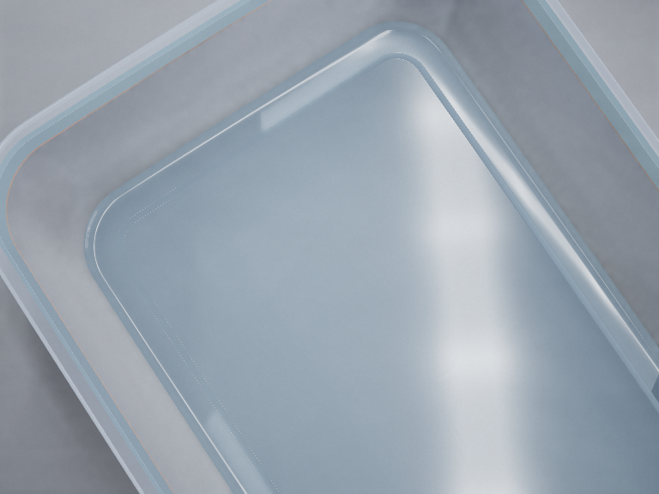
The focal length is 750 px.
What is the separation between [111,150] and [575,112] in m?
0.105

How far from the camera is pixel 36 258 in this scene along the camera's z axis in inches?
6.14

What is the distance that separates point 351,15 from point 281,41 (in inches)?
0.93

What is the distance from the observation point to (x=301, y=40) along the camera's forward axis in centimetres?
18.6

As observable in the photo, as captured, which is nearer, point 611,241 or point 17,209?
point 17,209

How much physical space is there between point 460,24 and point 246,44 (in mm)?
59

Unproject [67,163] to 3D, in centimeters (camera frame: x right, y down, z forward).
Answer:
(-5.7, -1.8, 16.5)

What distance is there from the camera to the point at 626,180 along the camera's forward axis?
164mm

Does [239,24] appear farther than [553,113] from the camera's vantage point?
No

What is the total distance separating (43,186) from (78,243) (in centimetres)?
3.3

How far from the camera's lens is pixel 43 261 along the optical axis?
16.0 cm

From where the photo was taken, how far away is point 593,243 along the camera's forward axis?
0.201 meters

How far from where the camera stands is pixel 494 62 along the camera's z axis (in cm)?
18.8

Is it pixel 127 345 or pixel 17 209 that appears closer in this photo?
pixel 17 209

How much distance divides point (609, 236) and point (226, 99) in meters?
0.102

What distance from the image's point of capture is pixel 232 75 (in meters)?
0.179

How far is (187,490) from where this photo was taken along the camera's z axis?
0.154 m

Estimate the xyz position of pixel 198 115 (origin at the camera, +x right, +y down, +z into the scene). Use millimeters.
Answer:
(-33, -33, 189)

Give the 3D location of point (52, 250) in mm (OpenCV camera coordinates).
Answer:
(-63, 1, 172)

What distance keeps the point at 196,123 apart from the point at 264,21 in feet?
0.132

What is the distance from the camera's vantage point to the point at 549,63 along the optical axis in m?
0.163
